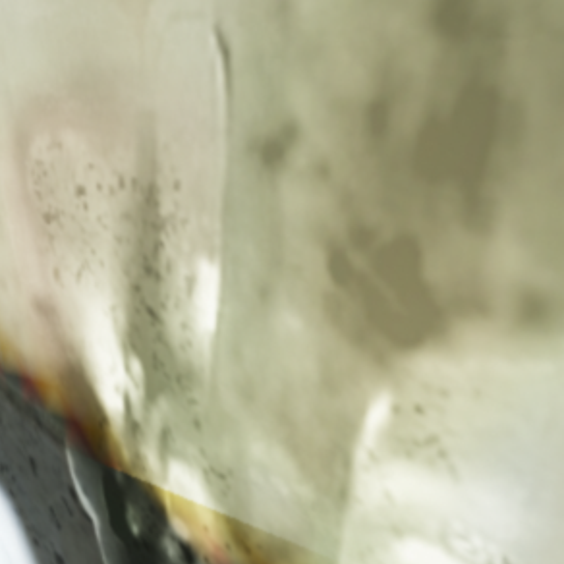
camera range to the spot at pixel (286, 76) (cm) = 15
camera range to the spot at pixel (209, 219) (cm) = 18
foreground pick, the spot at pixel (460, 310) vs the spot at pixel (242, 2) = spot at pixel (460, 310)
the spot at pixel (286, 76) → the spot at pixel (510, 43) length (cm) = 5
